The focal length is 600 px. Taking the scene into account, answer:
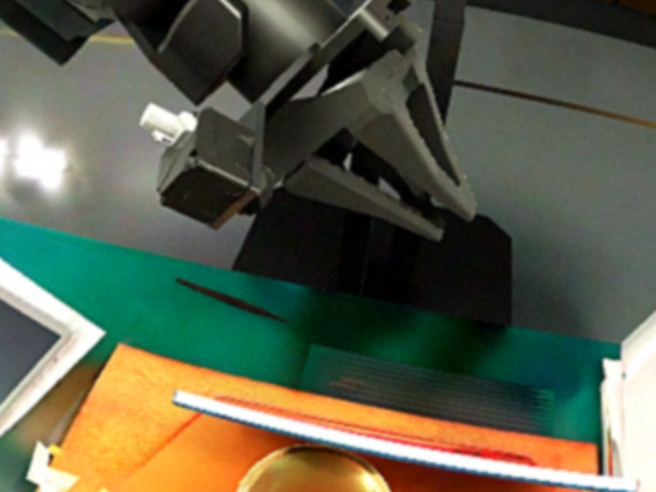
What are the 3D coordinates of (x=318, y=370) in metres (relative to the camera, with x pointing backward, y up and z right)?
(-0.509, -0.107, -0.007)

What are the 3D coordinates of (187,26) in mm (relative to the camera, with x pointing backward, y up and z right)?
(-215, 85, -54)

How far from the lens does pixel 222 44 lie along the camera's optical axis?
0.216 metres

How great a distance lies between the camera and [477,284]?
1273 millimetres

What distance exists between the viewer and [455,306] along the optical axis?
1.226m

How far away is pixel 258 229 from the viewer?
1351 mm

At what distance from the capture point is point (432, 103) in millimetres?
262

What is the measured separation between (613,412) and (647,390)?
0.070 m

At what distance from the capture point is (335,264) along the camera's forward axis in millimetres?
1290

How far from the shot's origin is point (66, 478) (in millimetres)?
399

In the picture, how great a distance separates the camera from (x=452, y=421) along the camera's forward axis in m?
0.479

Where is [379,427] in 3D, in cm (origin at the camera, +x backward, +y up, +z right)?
(-45.7, -14.3, 4.1)

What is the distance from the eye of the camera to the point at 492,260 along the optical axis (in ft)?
4.355
